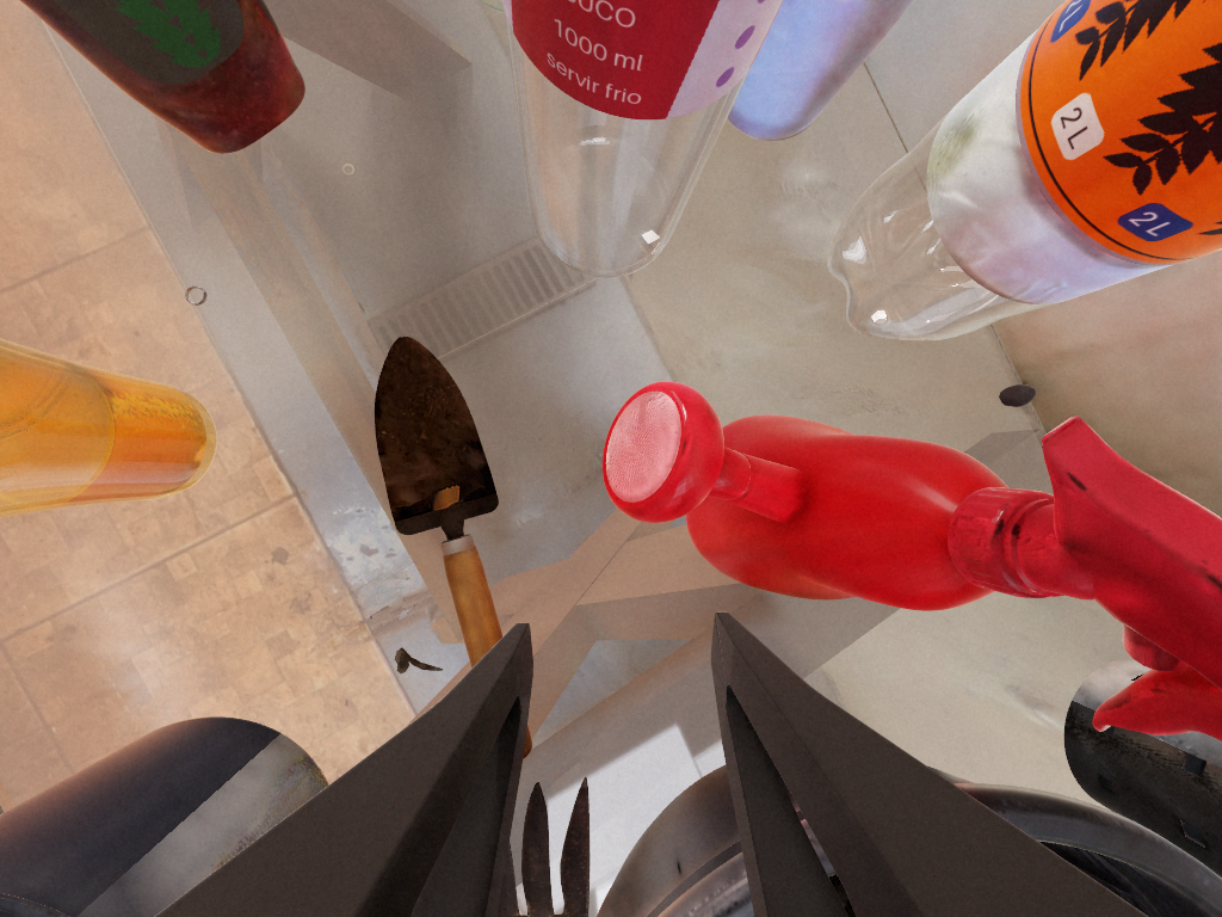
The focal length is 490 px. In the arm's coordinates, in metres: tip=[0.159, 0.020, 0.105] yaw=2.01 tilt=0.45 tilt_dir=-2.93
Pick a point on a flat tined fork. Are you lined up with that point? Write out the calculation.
Flat tined fork: at (579, 839)
Where the gripper would land: (584, 532)
Offset right in the image: about -0.003 m
Offset up in the image: about -0.182 m
Image right, in the arm's axes = (cos(yaw), sin(yaw)) = (cos(2.01), sin(2.01)) = (-0.425, 0.905)
Image up, in the arm's axes = (-sin(yaw), cos(yaw)) = (-0.905, -0.425)
Move = offset right * image right + offset up * image up = -0.003 * (-0.425, 0.905) + (-0.182) * (-0.905, -0.425) = (0.166, 0.075) m
New position = tip + move = (0.159, 0.020) + (0.166, 0.075) = (0.325, 0.095) m
Length of the move = sqrt(0.166^2 + 0.075^2) = 0.182 m
Lined up (within 0.02 m)? 0.182 >= 0.02, so no
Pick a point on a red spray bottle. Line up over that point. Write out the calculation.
Red spray bottle: at (875, 531)
Where the gripper would land: (584, 532)
Offset right in the image: about 0.094 m
Offset up in the image: about 0.017 m
Image right, in the arm's axes = (cos(yaw), sin(yaw)) = (cos(2.01), sin(2.01)) = (-0.425, 0.905)
Image up, in the arm's axes = (-sin(yaw), cos(yaw)) = (-0.905, -0.425)
Move = offset right * image right + offset up * image up = 0.094 * (-0.425, 0.905) + 0.017 * (-0.905, -0.425) = (-0.055, 0.078) m
New position = tip + move = (0.159, 0.020) + (-0.055, 0.078) = (0.104, 0.098) m
Length of the move = sqrt((-0.055)^2 + 0.078^2) = 0.095 m
Lined up already (within 0.02 m)? 0.095 >= 0.02, so no
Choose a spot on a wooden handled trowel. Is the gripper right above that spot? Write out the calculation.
Wooden handled trowel: at (427, 462)
Where the gripper would land: (584, 532)
Offset right in the image: about -0.092 m
Offset up in the image: about 0.042 m
Image right, in the arm's axes = (cos(yaw), sin(yaw)) = (cos(2.01), sin(2.01)) = (-0.425, 0.905)
Image up, in the arm's axes = (-sin(yaw), cos(yaw)) = (-0.905, -0.425)
Move = offset right * image right + offset up * image up = -0.092 * (-0.425, 0.905) + 0.042 * (-0.905, -0.425) = (0.001, -0.101) m
New position = tip + move = (0.159, 0.020) + (0.001, -0.101) = (0.160, -0.081) m
Length of the move = sqrt(0.001^2 + (-0.101)^2) = 0.101 m
Lined up (within 0.02 m)? 0.101 >= 0.02, so no
